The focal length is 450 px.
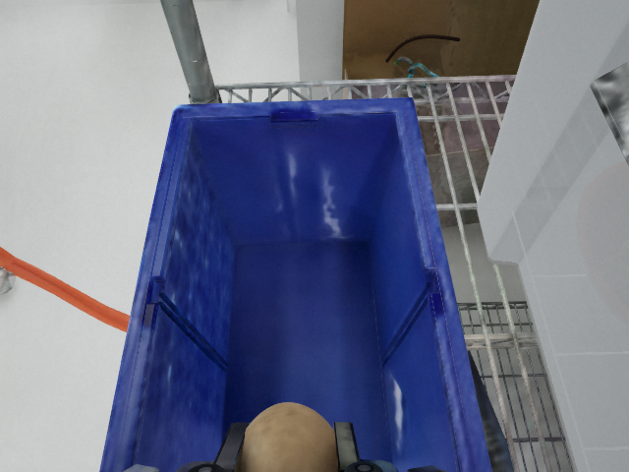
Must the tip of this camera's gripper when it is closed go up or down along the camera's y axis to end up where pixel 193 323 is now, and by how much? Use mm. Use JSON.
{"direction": "up", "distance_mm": 36}

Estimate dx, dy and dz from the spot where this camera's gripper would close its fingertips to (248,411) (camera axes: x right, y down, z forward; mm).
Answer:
(-35, 31, 117)

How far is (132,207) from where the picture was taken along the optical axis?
49.53 inches

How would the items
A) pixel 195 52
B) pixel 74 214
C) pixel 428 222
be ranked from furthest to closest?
pixel 74 214, pixel 195 52, pixel 428 222

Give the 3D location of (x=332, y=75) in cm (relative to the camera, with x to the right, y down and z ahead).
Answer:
(5.0, -44.1, 123.9)

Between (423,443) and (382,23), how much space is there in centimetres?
99.1

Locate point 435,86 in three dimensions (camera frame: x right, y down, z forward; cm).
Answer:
(30.4, -37.5, 113.0)

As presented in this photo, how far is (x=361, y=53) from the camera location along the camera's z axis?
1.06 m

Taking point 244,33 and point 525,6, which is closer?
point 525,6

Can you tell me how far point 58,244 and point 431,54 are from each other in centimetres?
106.9

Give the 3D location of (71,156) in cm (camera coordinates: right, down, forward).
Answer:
(-73.2, -23.8, 135.8)

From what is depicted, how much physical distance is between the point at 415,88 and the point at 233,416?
0.35 m

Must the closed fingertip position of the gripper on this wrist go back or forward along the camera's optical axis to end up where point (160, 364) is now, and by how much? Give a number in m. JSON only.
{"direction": "forward", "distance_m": 0.024}

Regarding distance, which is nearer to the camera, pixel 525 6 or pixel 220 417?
pixel 220 417

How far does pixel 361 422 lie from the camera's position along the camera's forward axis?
29.1 cm

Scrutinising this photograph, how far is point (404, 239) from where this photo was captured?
254 mm

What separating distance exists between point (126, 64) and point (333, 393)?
160.0 centimetres

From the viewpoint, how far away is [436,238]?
0.21 meters

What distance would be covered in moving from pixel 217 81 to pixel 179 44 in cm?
120.8

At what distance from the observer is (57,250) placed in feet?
3.91

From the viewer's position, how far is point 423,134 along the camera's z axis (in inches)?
40.99

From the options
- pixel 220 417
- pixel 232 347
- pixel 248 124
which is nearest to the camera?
pixel 248 124

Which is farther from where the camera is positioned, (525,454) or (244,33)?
(244,33)

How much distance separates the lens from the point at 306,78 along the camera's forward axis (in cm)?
125.0

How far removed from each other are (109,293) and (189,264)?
0.99 metres

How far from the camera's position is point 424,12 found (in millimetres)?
1004

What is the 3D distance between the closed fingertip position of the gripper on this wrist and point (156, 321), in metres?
0.08
